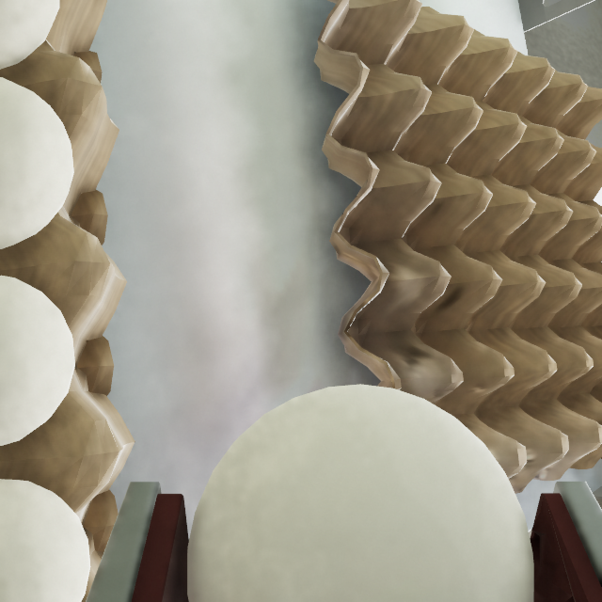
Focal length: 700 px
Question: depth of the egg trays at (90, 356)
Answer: The egg trays at (90, 356) sits about 221 millimetres away.

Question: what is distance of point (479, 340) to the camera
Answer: I'd say 433 millimetres.

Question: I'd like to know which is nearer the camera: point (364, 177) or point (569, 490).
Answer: The closer one is point (569, 490).

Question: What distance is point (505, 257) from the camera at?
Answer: 435 millimetres from the camera.

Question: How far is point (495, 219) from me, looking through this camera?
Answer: 428 millimetres, roughly.

